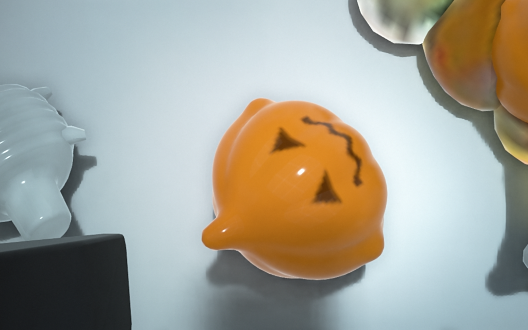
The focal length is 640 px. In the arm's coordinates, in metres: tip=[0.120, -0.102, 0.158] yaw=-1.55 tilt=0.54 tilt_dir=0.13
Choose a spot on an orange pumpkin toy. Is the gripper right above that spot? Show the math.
Orange pumpkin toy: pixel (310, 203)
Where the gripper would land: (339, 299)
Gap right in the picture: about -0.006 m
Gap up in the picture: about 0.016 m
Picture right, in the arm's axes = (cos(yaw), sin(yaw)) = (cos(-1.55), sin(-1.55)) = (0.021, -1.000)
Picture up, in the arm's axes = (-sin(yaw), cos(yaw)) = (1.000, 0.021)
Move = gap right * picture right + gap up * picture up = -0.006 * (0.021, -1.000) + 0.016 * (1.000, 0.021) = (0.016, 0.006) m
Goal = tip + move = (0.120, -0.102) + (0.016, 0.006) = (0.136, -0.096) m
Length of the move = sqrt(0.016^2 + 0.006^2) = 0.017 m
Lined up (within 0.02 m)? 0.017 < 0.02, so yes
